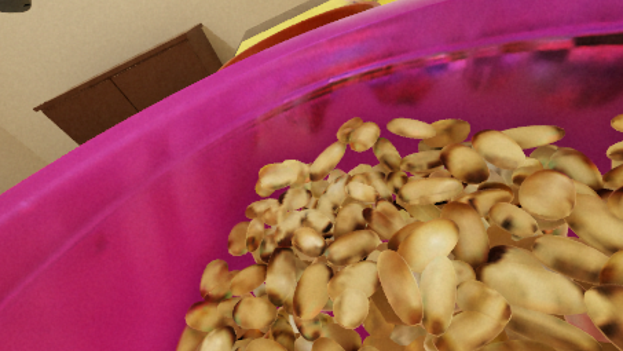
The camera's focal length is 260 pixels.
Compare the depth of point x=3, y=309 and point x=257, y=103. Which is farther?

point x=257, y=103

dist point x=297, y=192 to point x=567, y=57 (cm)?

9.5 cm

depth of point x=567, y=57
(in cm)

7.5 cm

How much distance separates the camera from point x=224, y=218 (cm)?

10.9 cm

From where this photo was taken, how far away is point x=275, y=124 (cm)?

10.6 cm

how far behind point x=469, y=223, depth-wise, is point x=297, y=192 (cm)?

4.0 cm

